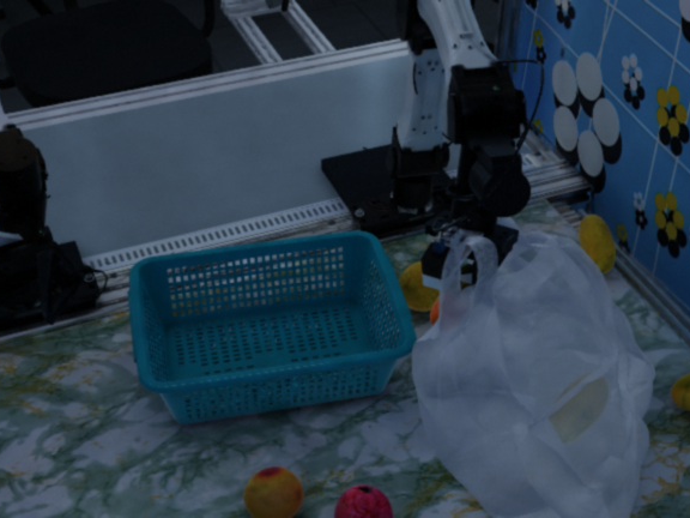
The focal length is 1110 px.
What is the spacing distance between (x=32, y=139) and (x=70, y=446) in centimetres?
73.7

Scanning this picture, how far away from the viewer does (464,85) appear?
128.1 centimetres

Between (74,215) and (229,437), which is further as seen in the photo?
(74,215)

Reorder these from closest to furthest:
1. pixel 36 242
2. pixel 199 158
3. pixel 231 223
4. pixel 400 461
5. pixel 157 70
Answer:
pixel 36 242 → pixel 400 461 → pixel 231 223 → pixel 199 158 → pixel 157 70

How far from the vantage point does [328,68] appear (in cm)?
217.9

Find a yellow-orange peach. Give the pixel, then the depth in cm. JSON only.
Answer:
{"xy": [277, 501], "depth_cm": 128.2}

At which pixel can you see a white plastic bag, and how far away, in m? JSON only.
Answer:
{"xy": [560, 354], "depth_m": 1.288}

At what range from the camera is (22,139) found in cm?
128.2

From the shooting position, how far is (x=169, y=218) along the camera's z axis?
5.863 ft

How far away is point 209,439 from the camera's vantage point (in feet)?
4.68

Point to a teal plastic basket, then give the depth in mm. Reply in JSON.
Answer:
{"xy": [151, 279], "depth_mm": 1546}

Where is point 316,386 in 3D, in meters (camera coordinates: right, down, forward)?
(-0.036, 0.165, 1.432)

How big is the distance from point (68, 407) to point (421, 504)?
483 mm

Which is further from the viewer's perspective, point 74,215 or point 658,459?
point 74,215

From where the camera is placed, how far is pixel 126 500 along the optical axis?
134.9 centimetres

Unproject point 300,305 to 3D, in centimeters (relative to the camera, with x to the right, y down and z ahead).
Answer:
(-6.5, 6.7, 161.5)

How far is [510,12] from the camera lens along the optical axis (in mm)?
1924

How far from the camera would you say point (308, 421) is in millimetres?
1449

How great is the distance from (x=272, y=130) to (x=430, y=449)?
2.580ft

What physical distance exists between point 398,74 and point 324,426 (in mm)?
920
